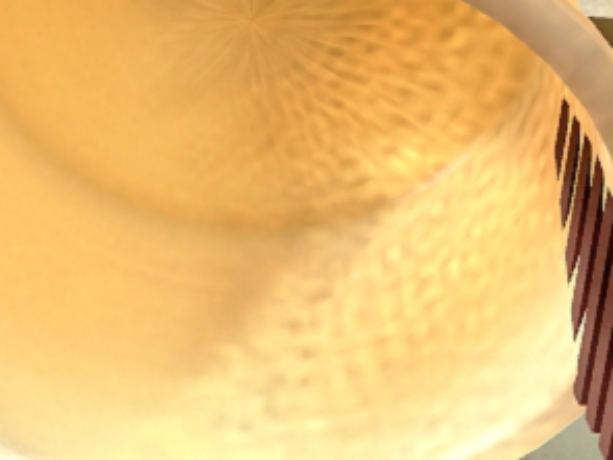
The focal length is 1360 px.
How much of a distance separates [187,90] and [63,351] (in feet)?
0.085

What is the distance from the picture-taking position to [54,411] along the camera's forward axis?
11.5 centimetres

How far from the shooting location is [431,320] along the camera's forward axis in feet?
0.398

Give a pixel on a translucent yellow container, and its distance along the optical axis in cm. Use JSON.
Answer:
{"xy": [257, 195], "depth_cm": 13.2}

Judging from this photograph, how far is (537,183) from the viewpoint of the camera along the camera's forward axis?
0.380 ft

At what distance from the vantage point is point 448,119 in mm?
125

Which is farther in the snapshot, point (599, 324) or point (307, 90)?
point (307, 90)

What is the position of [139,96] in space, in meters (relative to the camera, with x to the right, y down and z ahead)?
(-0.015, -0.012, 0.124)

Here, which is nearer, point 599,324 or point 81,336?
point 599,324

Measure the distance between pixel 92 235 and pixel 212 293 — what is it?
0.013 metres

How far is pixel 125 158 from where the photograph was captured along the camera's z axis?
5.10 inches

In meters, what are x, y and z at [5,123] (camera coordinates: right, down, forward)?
(-0.028, -0.010, 0.126)

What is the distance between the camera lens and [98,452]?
4.54 inches

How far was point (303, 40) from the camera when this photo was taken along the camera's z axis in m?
0.120

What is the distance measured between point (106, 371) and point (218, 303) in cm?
1.4

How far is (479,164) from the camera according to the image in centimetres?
12.7

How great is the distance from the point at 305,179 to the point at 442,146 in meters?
0.013

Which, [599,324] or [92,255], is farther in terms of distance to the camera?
[92,255]
